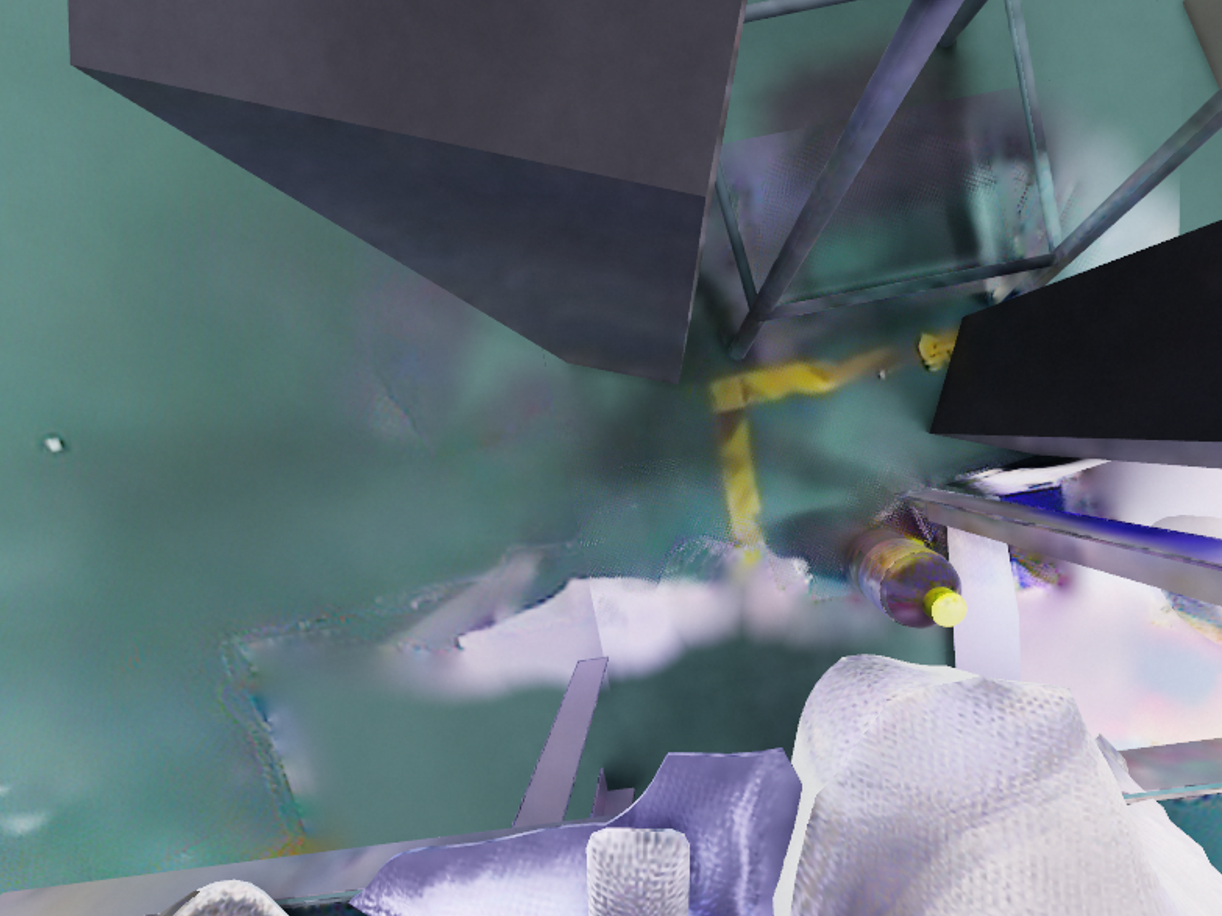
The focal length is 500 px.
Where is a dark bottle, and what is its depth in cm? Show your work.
Position in the image: (887, 556)
Endpoints: (876, 606), (924, 546)
Apparent span = sqrt((924 - 876)^2 + (606 - 546)^2) = 77 px
True span ≈ 8.3 cm
Distance = focal length * true span / apparent span = 500 * 8.3 / 77 = 53.9 cm
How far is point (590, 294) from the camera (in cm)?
23.0
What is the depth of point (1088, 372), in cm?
40.2
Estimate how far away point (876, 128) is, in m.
0.297
